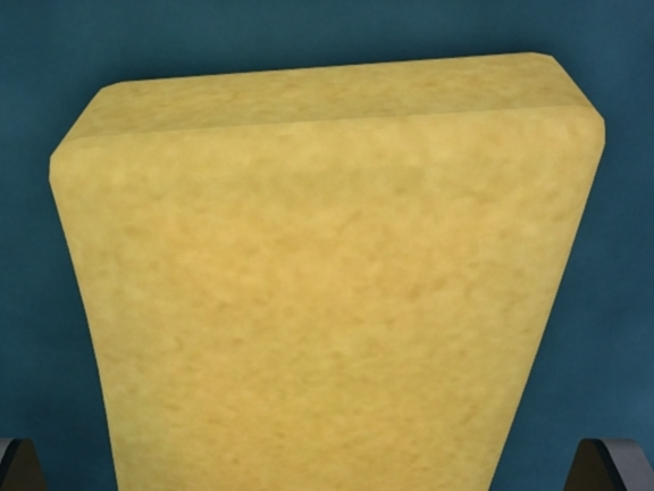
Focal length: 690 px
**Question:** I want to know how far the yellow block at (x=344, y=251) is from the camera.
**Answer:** about 9.8 centimetres

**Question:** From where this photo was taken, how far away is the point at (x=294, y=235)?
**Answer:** about 9.6 centimetres

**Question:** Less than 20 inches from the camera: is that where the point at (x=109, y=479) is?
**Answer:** yes

